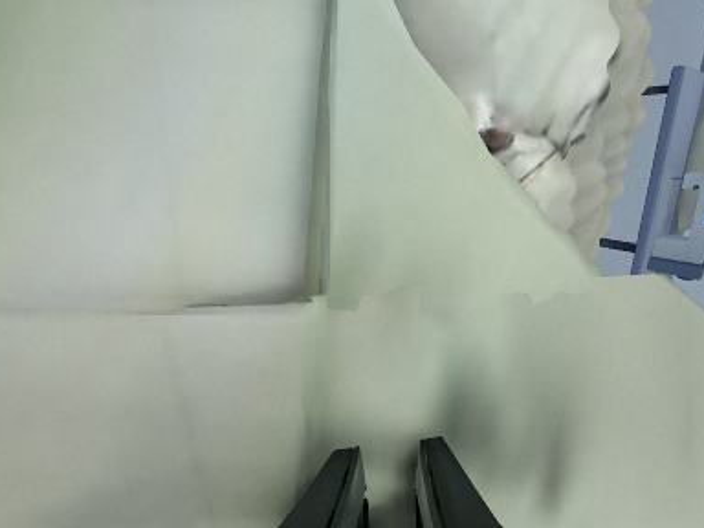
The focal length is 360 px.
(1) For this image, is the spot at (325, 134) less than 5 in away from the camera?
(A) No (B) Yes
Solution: B
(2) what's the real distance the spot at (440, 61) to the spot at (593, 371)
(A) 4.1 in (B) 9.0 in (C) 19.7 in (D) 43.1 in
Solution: C
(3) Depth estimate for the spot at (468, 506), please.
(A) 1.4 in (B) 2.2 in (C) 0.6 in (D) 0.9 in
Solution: B
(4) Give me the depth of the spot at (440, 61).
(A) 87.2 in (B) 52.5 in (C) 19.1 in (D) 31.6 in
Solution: C
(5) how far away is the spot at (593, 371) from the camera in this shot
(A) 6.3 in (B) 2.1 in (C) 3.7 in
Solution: C
